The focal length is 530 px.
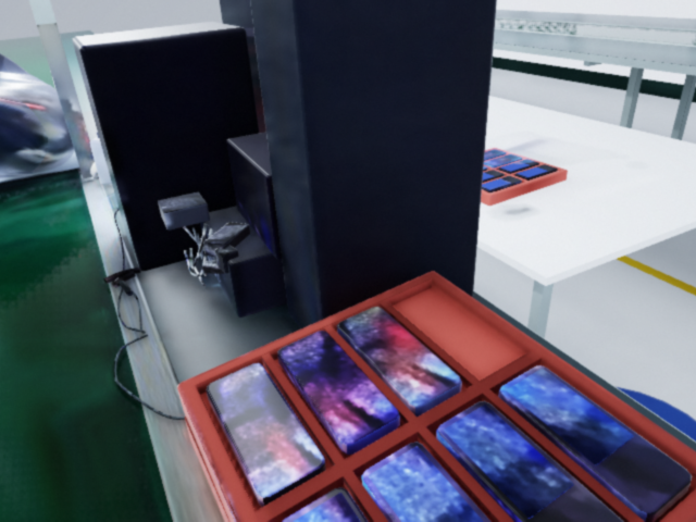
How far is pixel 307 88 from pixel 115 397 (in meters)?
0.400

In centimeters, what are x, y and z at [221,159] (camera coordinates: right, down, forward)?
(-19.7, -15.8, 81.9)

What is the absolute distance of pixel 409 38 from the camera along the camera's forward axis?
50.4cm

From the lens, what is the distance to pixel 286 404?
17.19 inches

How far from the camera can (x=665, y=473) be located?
369mm

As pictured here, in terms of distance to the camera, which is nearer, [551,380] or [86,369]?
[551,380]

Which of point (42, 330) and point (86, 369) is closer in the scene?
point (86, 369)

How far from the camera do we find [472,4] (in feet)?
1.715

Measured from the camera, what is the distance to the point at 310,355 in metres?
0.488

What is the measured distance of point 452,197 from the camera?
2.019ft

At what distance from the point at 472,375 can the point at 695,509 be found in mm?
171

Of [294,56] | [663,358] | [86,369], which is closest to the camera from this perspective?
[294,56]

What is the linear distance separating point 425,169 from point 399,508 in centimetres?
35.1

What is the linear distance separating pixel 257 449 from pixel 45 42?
3.540ft

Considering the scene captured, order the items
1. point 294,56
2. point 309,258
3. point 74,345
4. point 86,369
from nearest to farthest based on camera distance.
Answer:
1. point 294,56
2. point 309,258
3. point 86,369
4. point 74,345

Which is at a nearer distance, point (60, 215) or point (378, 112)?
point (378, 112)

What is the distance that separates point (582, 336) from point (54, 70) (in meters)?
1.744

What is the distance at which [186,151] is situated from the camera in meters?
0.789

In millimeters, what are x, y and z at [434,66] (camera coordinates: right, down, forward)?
(85, -193, 531)

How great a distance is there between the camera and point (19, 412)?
576 millimetres

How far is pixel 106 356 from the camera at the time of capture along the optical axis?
2.156 ft

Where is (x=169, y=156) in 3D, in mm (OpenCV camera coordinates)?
(-266, -156, 779)

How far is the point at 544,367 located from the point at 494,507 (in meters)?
0.148
